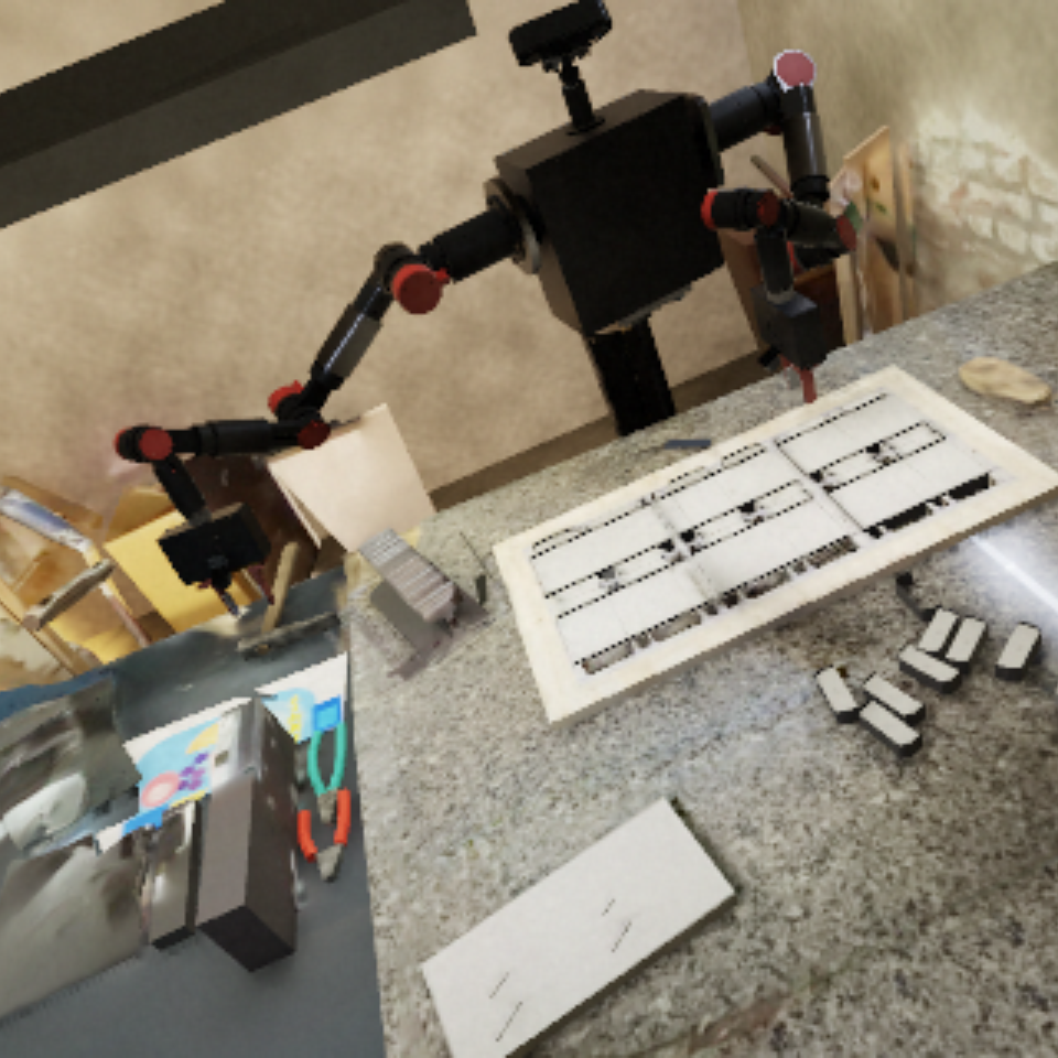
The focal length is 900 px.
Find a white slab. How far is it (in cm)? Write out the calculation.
Pixel: (646, 874)
Edges: (443, 1030), (701, 849)
Span in the image = sqrt((701 - 443)^2 + (1030 - 849)^2) = 315 px
True span ≈ 29.4 cm
Distance from the camera = focal length * true span / span in the image = 900 * 29.4 / 315 = 84.0 cm
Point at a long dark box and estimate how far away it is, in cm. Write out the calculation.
Pixel: (252, 778)
Edges: (246, 700), (246, 968)
Span in the image = 968 - 700 = 268 px
True span ≈ 33.3 cm
Distance from the camera = focal length * true span / span in the image = 900 * 33.3 / 268 = 111.8 cm
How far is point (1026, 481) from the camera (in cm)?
115.4
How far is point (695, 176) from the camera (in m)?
1.513
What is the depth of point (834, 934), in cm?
81.0
